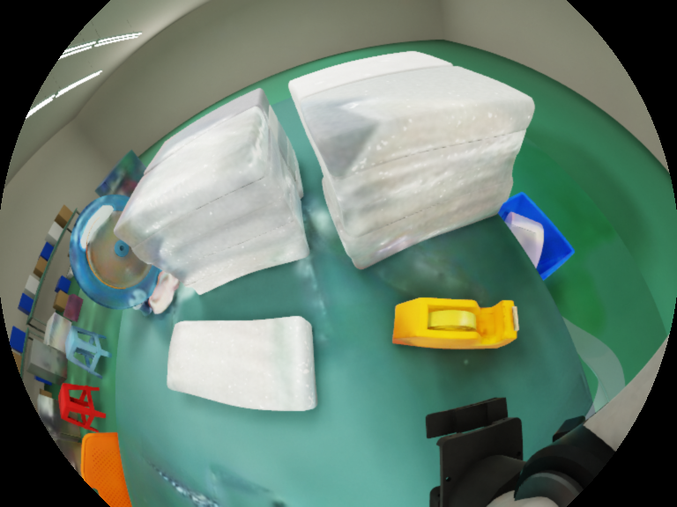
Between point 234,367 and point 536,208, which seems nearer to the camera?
point 234,367

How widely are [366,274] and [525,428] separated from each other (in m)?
0.366

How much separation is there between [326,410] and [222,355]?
185mm

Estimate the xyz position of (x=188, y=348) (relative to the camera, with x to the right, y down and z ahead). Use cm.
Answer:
(-27.3, 17.2, 34.2)

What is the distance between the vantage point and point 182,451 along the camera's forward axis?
10.53 inches

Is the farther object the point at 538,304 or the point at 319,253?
the point at 319,253

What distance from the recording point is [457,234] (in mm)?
385

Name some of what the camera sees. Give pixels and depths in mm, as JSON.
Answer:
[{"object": "white package", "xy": [286, 370], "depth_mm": 292}, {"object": "tape dispenser", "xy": [493, 333], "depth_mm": 242}]

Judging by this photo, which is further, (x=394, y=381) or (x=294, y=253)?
(x=294, y=253)

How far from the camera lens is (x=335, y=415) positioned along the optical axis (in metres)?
0.280

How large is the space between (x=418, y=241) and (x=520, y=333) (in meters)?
0.233

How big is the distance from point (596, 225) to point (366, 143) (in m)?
2.013

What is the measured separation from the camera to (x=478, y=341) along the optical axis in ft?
0.762

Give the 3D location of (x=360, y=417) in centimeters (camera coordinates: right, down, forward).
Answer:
(3.0, 22.9, 27.1)

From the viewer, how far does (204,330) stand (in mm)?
356

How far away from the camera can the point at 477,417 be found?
126 millimetres

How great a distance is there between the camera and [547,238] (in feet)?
2.748

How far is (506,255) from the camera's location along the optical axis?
1.108 ft
